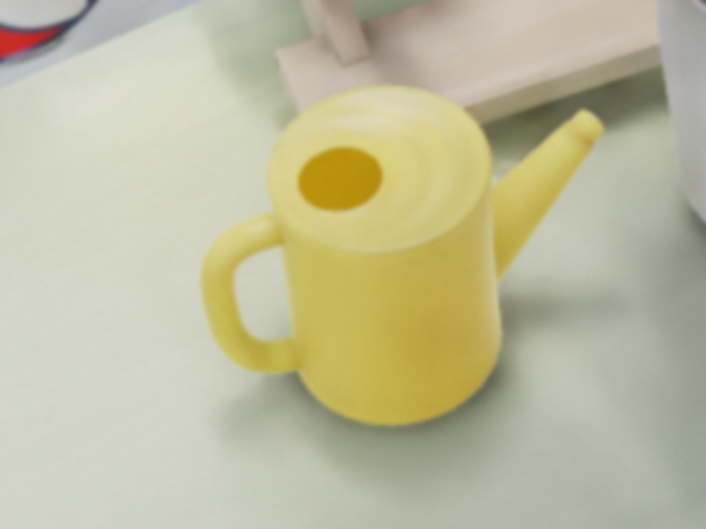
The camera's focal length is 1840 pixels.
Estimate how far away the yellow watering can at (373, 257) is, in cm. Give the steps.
Real size ~ 14.7 cm
Edge pixels: (311, 392), (446, 99)
Size in the image = sqrt((446 - 311)**2 + (392 - 99)**2) = 323 px
Distance from the camera = focal length * real size / size in the image = 1840 * 14.7 / 323 = 83.7 cm
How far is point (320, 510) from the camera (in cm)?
79.3
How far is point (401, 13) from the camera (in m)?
0.94
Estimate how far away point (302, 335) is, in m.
0.81
